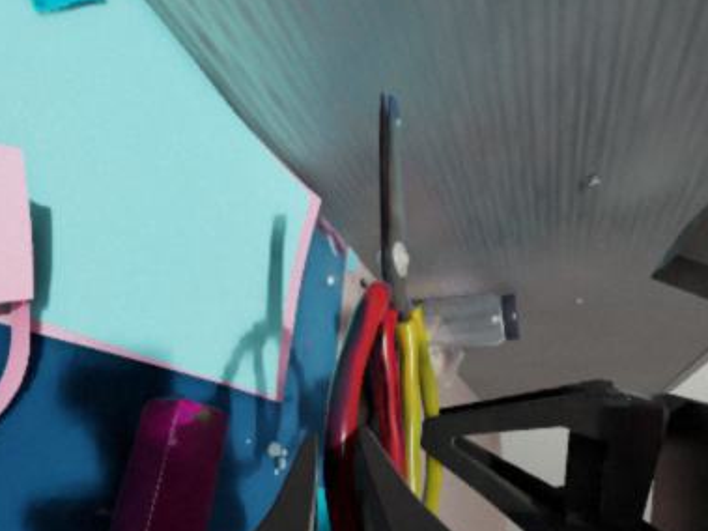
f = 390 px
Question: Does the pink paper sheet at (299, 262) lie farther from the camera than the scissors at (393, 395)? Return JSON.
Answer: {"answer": true}

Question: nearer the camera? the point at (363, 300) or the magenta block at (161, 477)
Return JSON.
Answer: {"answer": "point at (363, 300)"}

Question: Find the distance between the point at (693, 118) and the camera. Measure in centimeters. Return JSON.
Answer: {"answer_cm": 32.9}

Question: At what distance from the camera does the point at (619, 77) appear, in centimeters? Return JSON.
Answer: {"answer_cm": 30.1}

